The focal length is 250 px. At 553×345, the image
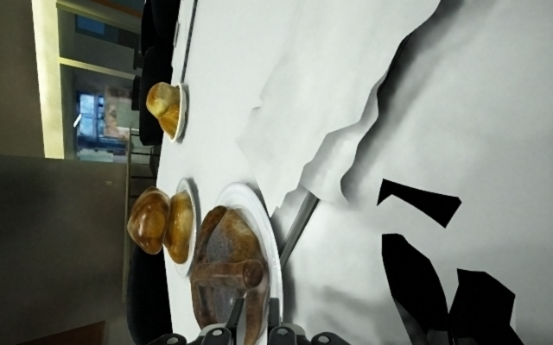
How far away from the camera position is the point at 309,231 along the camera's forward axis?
177 millimetres

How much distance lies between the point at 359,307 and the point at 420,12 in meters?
0.147

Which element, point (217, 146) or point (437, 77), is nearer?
point (437, 77)

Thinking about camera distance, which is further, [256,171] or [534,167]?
[256,171]

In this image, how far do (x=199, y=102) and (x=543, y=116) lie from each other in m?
0.464

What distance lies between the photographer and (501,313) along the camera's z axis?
0.046 feet

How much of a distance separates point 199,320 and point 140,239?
24.4 centimetres

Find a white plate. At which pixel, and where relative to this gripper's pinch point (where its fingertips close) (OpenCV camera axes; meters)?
(179, 269), offset (-0.175, 0.097, 0.316)

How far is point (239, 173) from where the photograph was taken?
28.7 centimetres

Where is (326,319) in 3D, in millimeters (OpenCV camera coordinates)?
(32, 95, 159)

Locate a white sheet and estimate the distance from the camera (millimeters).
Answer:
(346, 71), 139 millimeters

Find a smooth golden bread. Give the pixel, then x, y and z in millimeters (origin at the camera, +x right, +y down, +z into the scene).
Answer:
[163, 102], at (-247, -154, 537)

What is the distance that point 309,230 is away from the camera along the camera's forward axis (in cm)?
17.7

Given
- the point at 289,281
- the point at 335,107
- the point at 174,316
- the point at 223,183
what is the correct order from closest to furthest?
the point at 335,107 → the point at 289,281 → the point at 223,183 → the point at 174,316

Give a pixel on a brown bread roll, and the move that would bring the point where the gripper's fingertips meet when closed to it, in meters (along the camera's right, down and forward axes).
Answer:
(153,199), offset (-0.198, -0.043, 0.263)

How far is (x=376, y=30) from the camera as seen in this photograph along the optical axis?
0.123 m

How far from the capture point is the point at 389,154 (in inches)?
5.05

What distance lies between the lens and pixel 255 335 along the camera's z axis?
8.24 inches

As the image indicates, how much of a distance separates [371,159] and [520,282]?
7.6 cm

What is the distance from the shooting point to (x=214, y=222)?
0.895 ft

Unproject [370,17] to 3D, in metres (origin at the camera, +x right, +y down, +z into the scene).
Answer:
(0.050, -0.082, 0.130)
